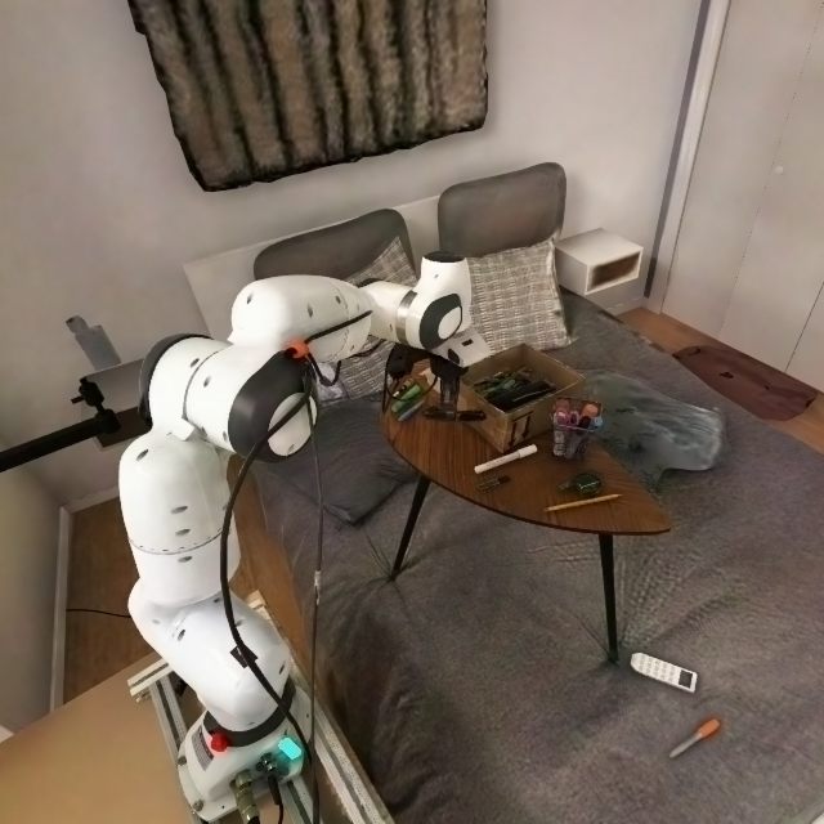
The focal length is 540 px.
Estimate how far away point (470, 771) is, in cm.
113.4
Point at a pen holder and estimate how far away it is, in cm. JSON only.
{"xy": [574, 457], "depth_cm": 113.5}
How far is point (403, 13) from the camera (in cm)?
183.9
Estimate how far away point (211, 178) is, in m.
1.88
